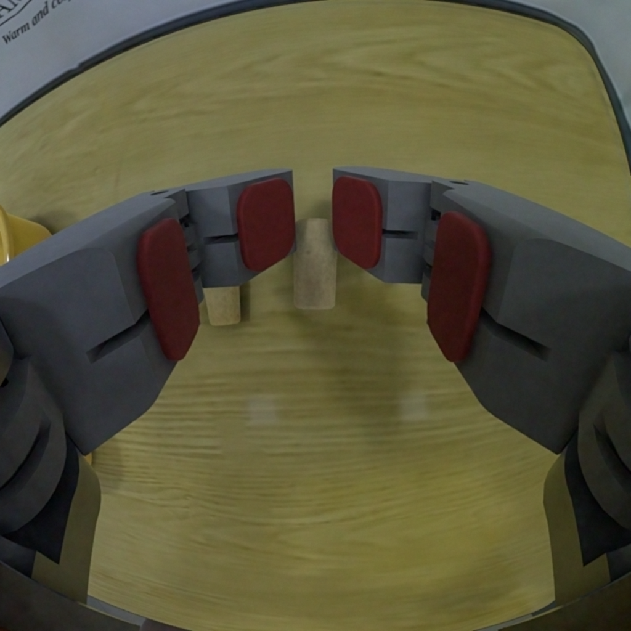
viewer distance to the point at (624, 178) ... 15.7 centimeters.
the point at (86, 174) depth estimate ... 19.2 centimeters.
the point at (191, 380) camera depth ... 19.9 centimeters.
depth at the point at (482, 47) ... 15.8 centimeters.
the point at (187, 356) observed depth ... 19.7 centimeters.
range the point at (86, 174) to the point at (380, 137) ... 21.6 centimeters.
measured depth of the point at (380, 137) ... 17.4 centimeters.
